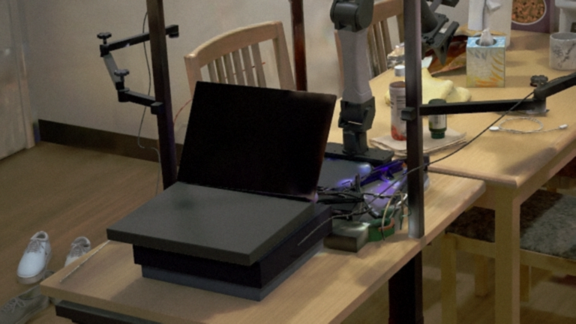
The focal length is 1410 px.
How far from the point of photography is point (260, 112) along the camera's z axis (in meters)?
3.275

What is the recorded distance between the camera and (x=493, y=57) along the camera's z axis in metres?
4.300

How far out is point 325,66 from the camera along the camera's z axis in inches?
213.48

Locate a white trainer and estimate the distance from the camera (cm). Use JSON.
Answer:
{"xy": [37, 257], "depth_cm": 505.1}

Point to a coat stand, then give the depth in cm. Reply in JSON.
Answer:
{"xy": [301, 42], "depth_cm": 509.1}

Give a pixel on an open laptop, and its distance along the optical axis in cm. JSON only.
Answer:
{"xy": [242, 158], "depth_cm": 327.7}

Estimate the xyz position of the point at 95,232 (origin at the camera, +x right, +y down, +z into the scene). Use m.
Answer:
(-0.734, 0.267, 5.396)

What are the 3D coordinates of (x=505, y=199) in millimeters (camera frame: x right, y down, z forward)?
(568, 99, 3685)

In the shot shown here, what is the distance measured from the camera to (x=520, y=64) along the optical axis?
453.1 cm

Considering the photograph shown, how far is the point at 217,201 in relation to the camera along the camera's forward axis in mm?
3224

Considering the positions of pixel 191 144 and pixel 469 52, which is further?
pixel 469 52

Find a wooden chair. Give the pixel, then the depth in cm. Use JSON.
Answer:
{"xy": [203, 57], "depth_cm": 454.5}

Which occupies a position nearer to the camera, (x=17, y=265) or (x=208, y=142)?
(x=208, y=142)

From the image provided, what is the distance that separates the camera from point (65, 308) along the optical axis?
311.7 cm

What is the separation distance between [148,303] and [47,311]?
5.976 feet

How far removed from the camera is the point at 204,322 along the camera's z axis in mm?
2957

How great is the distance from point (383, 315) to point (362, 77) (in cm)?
124.5

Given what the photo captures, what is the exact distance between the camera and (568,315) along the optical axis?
4563 millimetres

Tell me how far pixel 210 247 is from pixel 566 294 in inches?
80.36

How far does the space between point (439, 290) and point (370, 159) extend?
4.107ft

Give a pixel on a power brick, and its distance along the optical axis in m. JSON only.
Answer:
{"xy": [352, 231], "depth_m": 3.249}

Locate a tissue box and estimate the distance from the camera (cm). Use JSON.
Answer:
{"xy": [485, 61], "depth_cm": 430.8}

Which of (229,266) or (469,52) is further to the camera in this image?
(469,52)
